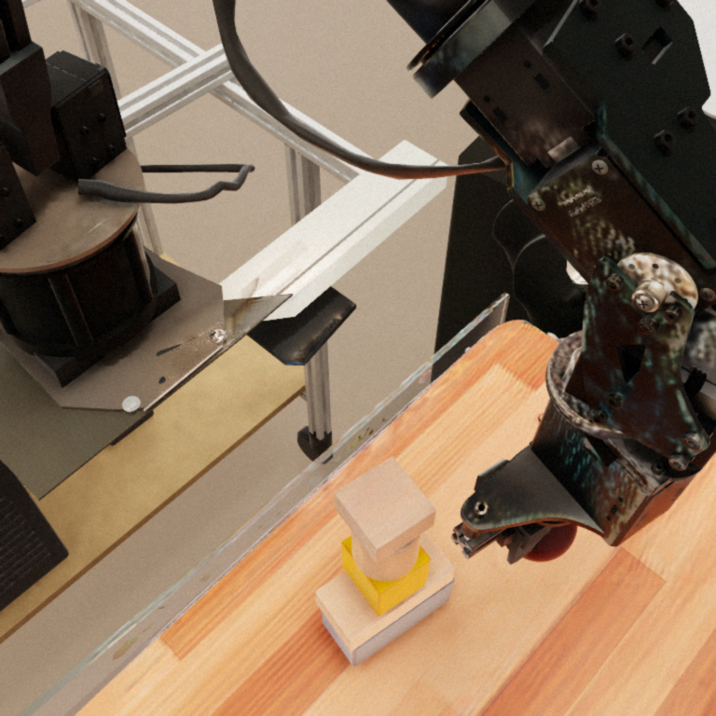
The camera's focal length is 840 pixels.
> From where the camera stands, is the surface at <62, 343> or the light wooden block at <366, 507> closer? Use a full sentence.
Of the surface at <62, 343> and the light wooden block at <366, 507>, the one in front from the camera's view is the light wooden block at <366, 507>.
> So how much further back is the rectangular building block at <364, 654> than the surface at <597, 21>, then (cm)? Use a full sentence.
Measured from the camera, the rectangular building block at <364, 654> sits behind the surface at <597, 21> by 21.3 cm.
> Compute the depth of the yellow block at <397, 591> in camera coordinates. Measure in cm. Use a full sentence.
Measured from the camera, the yellow block at <397, 591> is 37.1 cm away.
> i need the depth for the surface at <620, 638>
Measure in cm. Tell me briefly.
The scene depth at the surface at <620, 638> is 42.1 cm.
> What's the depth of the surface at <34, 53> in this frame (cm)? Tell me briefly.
The depth of the surface at <34, 53> is 35.5 cm.
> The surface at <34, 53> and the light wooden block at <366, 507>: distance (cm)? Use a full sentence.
The real-world distance between the surface at <34, 53> and the light wooden block at <366, 507> is approximately 23.4 cm.
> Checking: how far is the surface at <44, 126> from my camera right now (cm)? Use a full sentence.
Along the camera's viewing axis, the surface at <44, 126> is 38.4 cm out.
